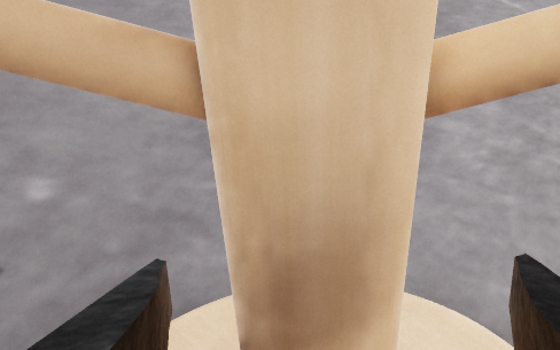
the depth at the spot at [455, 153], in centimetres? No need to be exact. 29
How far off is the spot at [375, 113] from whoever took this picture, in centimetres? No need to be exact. 7
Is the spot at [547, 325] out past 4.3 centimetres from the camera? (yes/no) Yes.
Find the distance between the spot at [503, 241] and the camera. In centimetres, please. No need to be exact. 25
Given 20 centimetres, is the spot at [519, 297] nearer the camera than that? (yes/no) Yes.
